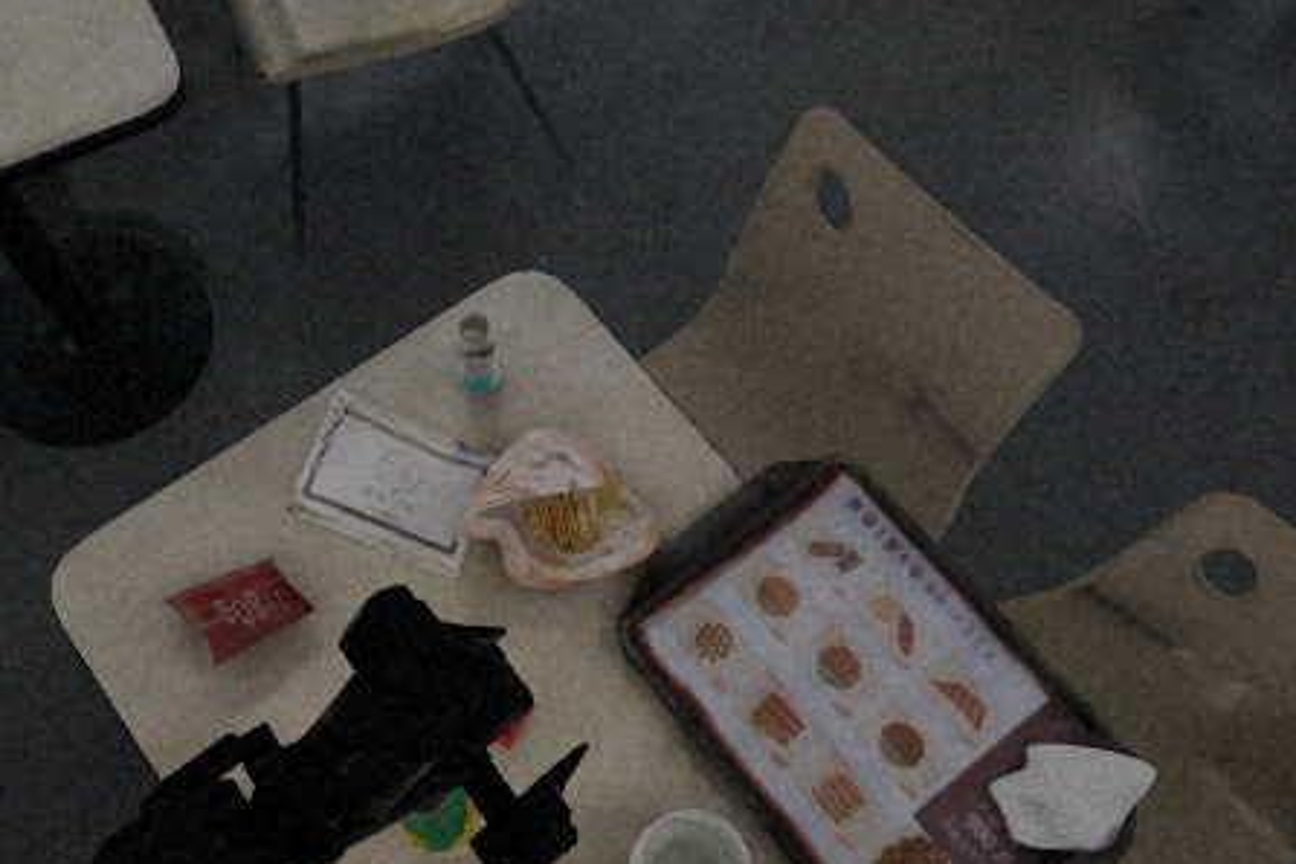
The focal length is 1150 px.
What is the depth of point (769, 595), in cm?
104.8
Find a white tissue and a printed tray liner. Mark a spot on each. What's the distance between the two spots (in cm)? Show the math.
White tissue: pixel (1051, 792), depth ≈ 95.6 cm
Printed tray liner: pixel (856, 607), depth ≈ 104.2 cm
Gap in the image plane ≈ 20.1 cm
Depth gap = 104.2 - 95.6 = 8.6 cm
Total distance = sqrt(gap in the image plane^2 + depth gap^2) = sqrt(20.1^2 + 8.6^2) = 21.9 cm
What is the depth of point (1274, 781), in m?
1.21
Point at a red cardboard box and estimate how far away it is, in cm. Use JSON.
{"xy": [250, 592], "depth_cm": 101.2}
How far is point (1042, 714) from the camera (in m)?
1.01
